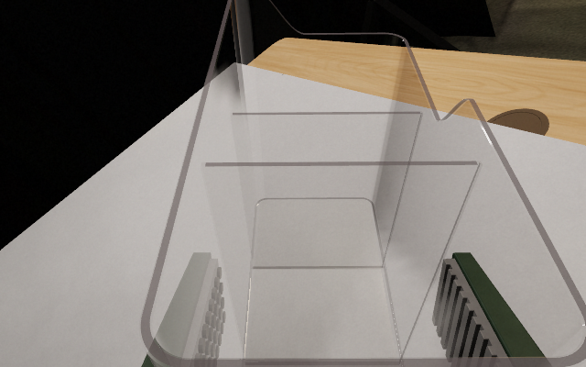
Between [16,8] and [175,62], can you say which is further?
[175,62]

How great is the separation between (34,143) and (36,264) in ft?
3.122

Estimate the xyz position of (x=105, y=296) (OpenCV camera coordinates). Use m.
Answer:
(-0.181, 0.109, 0.424)

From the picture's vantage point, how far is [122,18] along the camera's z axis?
55.71 inches

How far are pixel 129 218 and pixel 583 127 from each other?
46.2 cm

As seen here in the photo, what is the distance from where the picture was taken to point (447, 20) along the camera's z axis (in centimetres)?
170.4

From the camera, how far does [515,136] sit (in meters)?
0.296

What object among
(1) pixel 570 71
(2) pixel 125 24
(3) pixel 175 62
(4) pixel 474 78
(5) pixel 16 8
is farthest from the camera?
(3) pixel 175 62

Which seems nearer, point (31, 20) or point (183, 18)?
point (31, 20)

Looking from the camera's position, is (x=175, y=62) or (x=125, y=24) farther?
(x=175, y=62)

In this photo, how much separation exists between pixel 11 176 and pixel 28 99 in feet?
0.811

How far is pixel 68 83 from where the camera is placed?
1.382m

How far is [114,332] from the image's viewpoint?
374 millimetres

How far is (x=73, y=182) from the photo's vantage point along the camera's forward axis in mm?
1462

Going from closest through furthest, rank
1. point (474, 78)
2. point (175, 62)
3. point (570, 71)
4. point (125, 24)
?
point (570, 71) → point (474, 78) → point (125, 24) → point (175, 62)

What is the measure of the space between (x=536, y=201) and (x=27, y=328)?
491 millimetres

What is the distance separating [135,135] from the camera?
154.7 cm

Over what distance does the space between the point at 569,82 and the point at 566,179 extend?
0.121 meters

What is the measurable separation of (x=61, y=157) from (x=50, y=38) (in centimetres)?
36.9

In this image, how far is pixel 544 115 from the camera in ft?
1.046

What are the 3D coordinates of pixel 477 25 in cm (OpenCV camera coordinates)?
(67.5, -57.8, 160.4)

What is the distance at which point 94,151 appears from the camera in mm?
1492

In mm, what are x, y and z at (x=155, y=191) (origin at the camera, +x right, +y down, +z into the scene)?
(-171, 10, 545)
